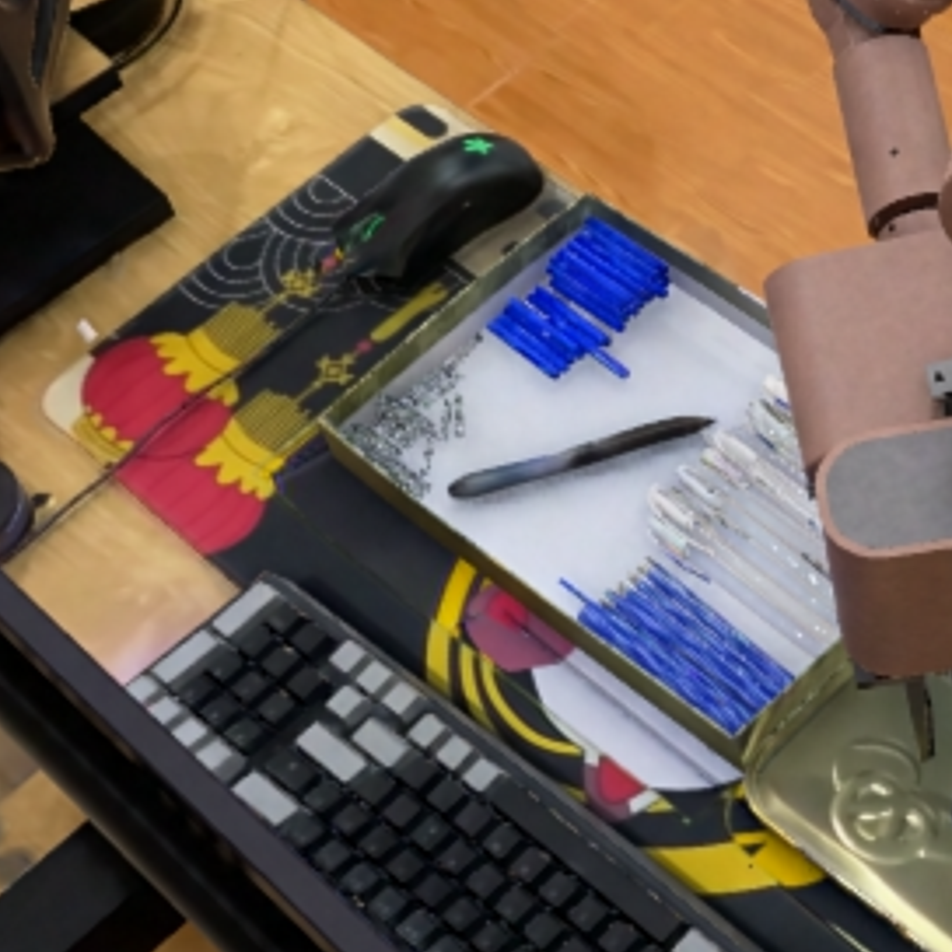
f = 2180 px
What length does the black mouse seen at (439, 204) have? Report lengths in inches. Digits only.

5.0

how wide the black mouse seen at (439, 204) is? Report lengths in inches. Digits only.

2.3

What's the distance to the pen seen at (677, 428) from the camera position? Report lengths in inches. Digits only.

45.0

